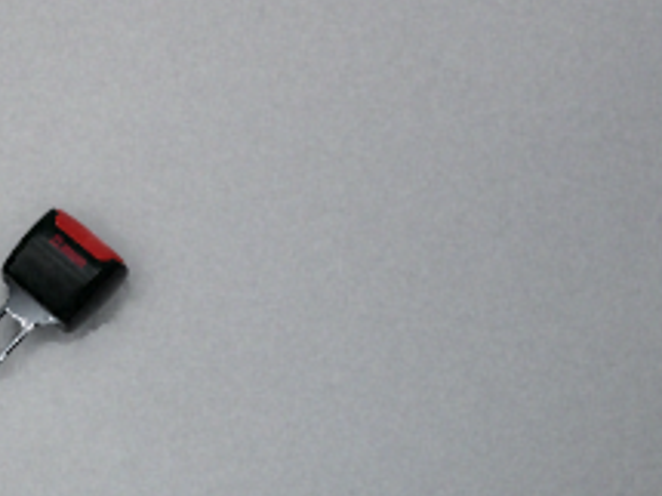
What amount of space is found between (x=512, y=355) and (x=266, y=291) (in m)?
0.127

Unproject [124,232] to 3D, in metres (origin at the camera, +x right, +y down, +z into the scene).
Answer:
(-0.104, -0.008, 1.922)

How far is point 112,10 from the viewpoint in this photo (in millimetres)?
1965

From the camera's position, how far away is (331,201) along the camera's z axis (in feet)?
6.345

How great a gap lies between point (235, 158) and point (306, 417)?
0.142 m

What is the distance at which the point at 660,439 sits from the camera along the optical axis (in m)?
1.899

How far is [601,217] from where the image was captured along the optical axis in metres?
1.939

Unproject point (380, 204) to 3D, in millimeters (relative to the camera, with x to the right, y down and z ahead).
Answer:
(25, -22, 1935)

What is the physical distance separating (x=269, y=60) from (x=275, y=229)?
93 millimetres

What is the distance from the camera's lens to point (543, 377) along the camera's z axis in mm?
1907

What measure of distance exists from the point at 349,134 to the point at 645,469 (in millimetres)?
228

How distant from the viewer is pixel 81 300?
187.8 centimetres

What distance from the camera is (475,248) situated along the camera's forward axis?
1.930 metres

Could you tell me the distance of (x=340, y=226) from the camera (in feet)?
6.331
